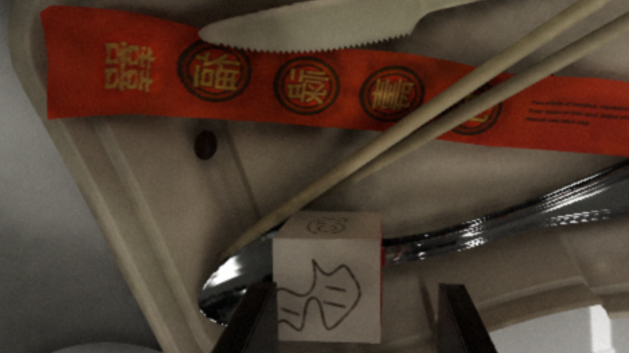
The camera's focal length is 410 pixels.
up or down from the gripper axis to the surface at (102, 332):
down
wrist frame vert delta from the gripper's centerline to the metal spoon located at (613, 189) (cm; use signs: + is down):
-2
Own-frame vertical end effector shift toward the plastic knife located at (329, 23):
up
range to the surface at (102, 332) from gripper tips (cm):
13
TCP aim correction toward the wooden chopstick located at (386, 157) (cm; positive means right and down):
(1, -4)
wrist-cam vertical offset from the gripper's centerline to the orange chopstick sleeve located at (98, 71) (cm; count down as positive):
-6
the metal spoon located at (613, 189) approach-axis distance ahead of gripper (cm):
4
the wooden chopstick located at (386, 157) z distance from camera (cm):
14
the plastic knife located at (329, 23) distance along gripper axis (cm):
2
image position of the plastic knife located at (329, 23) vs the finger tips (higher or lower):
higher
